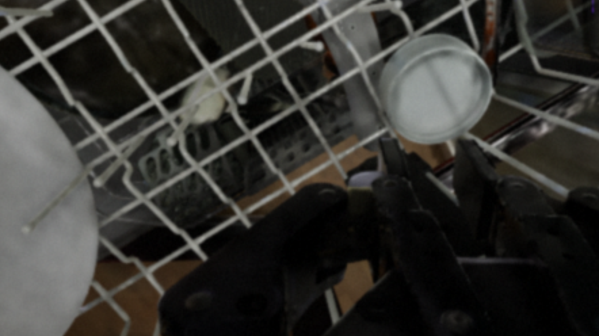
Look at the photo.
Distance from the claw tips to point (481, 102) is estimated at 149 mm.
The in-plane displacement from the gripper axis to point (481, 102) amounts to 64 mm right and 18 mm down.
